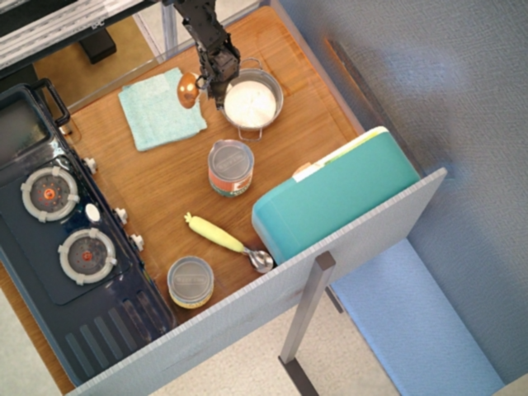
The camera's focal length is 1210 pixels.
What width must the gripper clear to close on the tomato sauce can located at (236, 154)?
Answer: 0.06 m
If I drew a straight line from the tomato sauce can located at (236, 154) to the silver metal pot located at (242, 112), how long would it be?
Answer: 0.12 m
